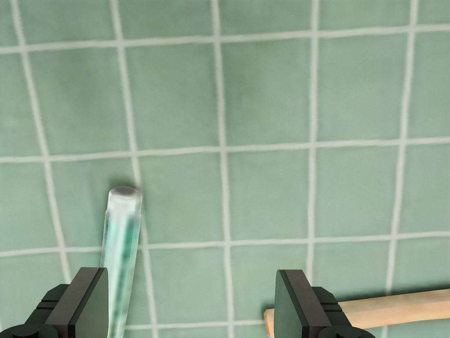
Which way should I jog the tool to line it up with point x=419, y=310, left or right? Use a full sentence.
The lateral correction needed for point x=419, y=310 is to the right.
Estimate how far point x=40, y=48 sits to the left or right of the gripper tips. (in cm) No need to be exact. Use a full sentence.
The arm's lateral step to align the jaws with point x=40, y=48 is 6 cm left.
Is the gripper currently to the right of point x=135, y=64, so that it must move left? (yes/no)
yes
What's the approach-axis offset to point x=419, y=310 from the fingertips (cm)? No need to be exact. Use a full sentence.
The approach-axis offset between the TCP and point x=419, y=310 is 9 cm.
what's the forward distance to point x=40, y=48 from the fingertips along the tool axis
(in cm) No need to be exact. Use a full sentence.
In the gripper's forward direction, the gap from the tips to point x=40, y=48 measures 8 cm.
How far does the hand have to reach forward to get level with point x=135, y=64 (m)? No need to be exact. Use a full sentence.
The forward distance from the fingertips along the gripper's axis to point x=135, y=64 is 0.08 m.
